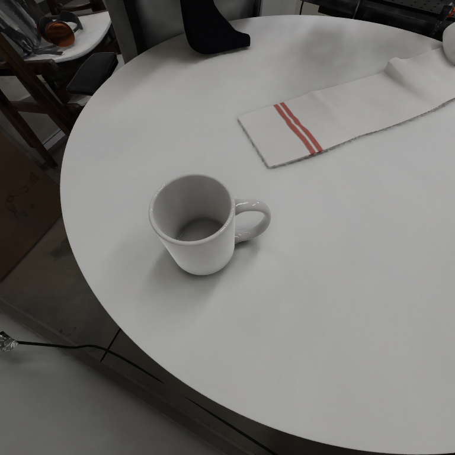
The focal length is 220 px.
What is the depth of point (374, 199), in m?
0.319
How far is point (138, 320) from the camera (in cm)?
24.7
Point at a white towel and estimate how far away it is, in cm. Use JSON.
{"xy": [409, 95], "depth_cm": 42.4}
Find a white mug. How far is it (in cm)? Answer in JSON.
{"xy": [195, 244], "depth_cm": 18.6}
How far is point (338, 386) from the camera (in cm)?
21.5
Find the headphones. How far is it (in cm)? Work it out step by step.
Location: (64, 37)
Endpoints: (46, 41), (74, 13)
Size in pixels = sqrt((74 - 46)**2 + (41 - 13)**2) = 40 px
Real size ~ 17.2 cm
Depth = focal length * real size / size in pixels = 220 * 17.2 / 40 = 94.6 cm
